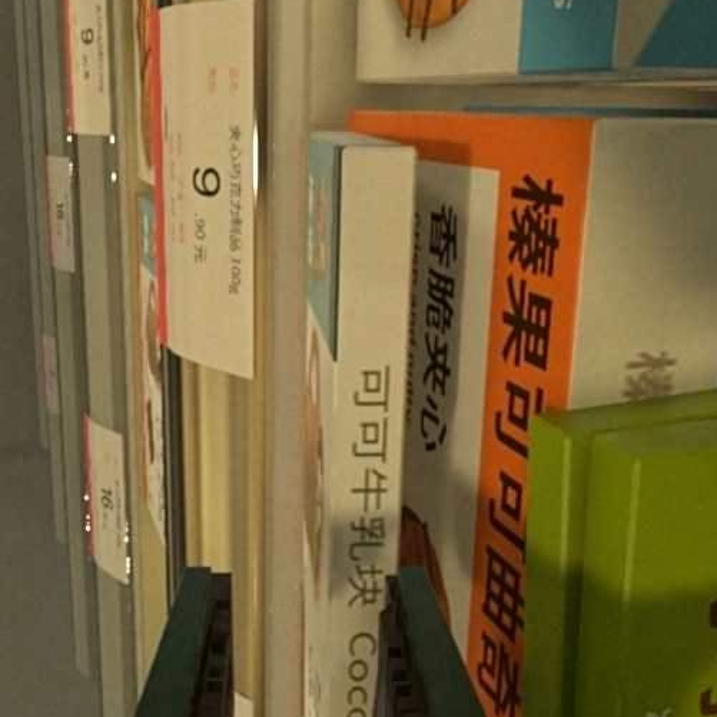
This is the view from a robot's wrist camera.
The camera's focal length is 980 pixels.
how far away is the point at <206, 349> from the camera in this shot About 23.6 centimeters from the camera.
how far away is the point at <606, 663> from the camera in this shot About 13.7 centimeters from the camera.
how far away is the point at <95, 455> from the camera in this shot About 51.7 centimeters from the camera.
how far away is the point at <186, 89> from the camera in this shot About 22.5 centimeters from the camera.
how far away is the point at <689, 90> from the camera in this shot About 25.2 centimeters from the camera.
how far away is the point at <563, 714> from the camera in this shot About 14.6 centimeters from the camera.
